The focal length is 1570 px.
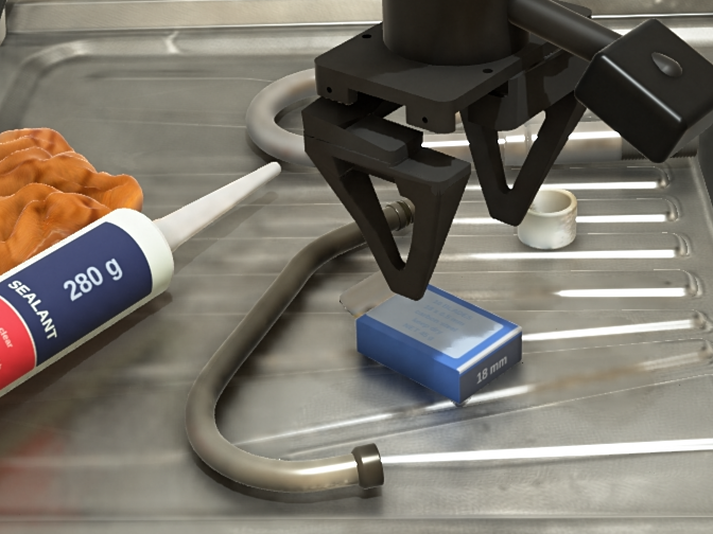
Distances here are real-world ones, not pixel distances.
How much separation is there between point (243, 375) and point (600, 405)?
0.522 feet

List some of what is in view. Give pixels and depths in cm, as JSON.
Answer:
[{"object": "curved metal spout pipe", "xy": [243, 468], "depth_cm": 63.1}]

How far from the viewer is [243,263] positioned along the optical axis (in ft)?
2.590

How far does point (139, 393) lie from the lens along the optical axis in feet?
2.287

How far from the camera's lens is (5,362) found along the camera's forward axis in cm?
66.8

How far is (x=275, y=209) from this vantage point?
2.729 feet

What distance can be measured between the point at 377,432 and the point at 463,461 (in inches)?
1.61

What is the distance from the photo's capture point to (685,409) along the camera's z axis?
67.2cm

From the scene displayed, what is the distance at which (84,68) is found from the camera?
3.262 ft

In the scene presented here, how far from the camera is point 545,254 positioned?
784mm

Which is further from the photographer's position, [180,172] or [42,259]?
[180,172]

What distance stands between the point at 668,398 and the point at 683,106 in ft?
0.584

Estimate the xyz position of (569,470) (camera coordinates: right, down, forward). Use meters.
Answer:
(0.087, 0.084, 0.644)

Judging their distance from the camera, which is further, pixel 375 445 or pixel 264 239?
pixel 264 239

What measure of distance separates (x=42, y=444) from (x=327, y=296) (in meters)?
0.162

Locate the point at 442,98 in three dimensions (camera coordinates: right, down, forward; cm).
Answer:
(3.1, -6.1, 56.3)

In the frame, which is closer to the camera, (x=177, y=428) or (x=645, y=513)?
(x=645, y=513)

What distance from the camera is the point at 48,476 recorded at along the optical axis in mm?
652
